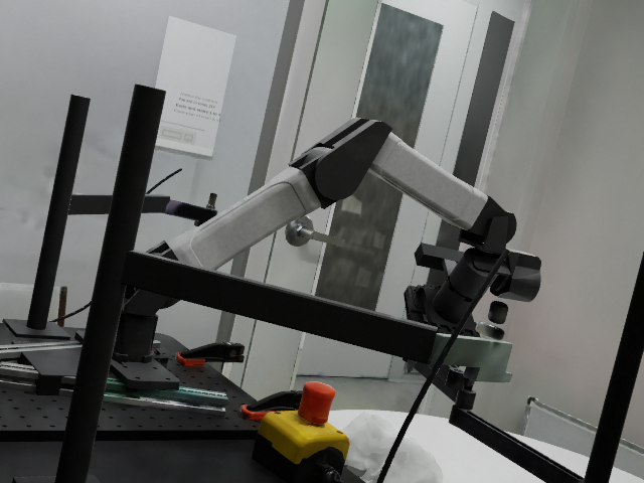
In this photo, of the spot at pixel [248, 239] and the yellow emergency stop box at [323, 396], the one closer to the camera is the yellow emergency stop box at [323, 396].
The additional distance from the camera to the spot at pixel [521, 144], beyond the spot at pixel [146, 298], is 176.3 cm.
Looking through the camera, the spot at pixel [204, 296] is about 80.0 cm away.
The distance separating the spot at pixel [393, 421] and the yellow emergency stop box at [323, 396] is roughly 85.1 cm.
